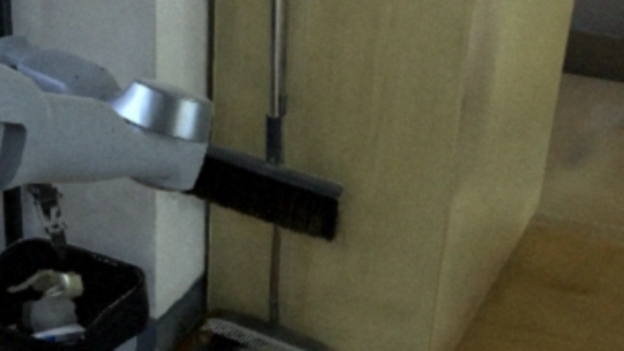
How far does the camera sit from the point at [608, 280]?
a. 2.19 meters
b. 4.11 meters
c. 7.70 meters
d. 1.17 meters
a

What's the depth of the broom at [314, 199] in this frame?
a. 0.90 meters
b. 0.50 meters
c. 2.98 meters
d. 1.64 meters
d

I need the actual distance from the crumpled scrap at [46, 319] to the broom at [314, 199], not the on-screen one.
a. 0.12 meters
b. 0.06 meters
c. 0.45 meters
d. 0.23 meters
c

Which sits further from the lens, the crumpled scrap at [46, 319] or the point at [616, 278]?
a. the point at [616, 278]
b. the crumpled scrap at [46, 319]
a

